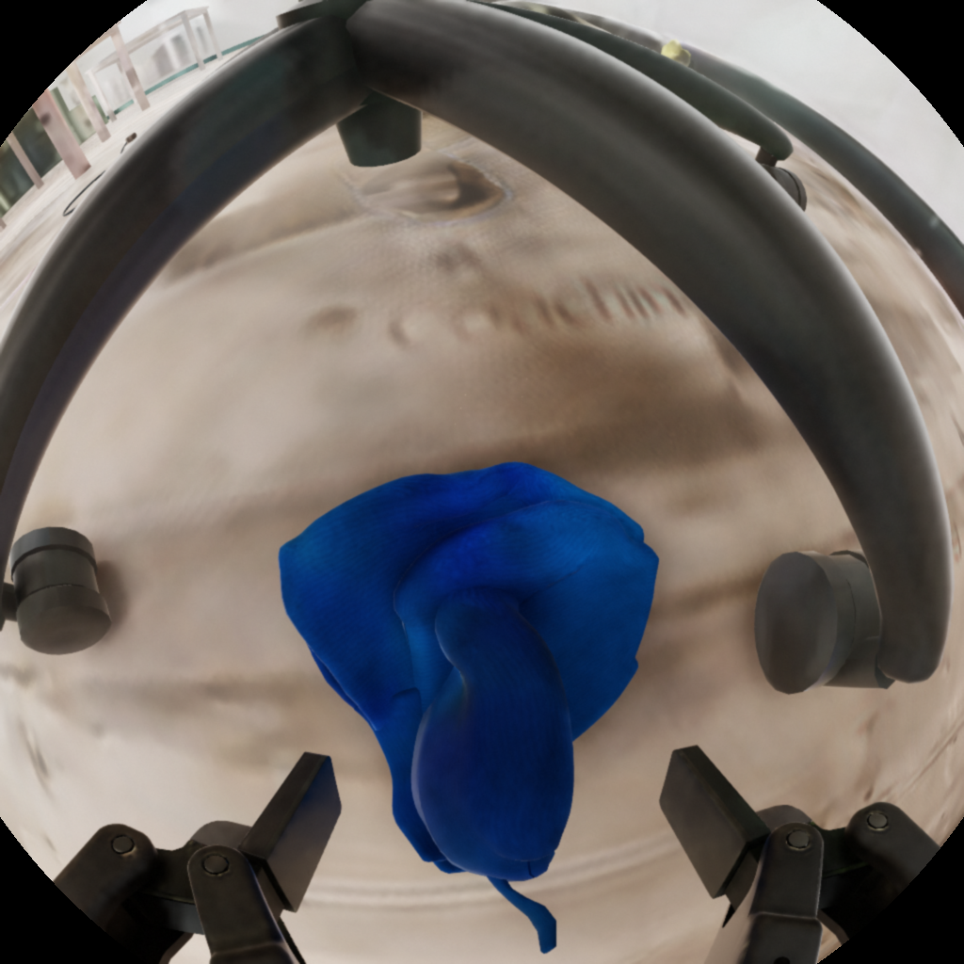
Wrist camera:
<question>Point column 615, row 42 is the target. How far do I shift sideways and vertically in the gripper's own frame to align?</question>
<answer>Go 6.7 cm to the right and 31.7 cm up.</answer>
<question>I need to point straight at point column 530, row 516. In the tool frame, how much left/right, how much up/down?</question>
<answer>To center point column 530, row 516 on the tool axis, the gripper moves 1.0 cm to the right and 6.6 cm up.</answer>
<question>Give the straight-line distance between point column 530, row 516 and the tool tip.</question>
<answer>About 7.7 cm.</answer>
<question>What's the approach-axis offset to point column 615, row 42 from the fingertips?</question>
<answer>Point column 615, row 42 is 2.3 cm ahead.</answer>
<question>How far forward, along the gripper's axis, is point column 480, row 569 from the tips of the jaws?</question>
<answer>2.4 cm ahead.</answer>
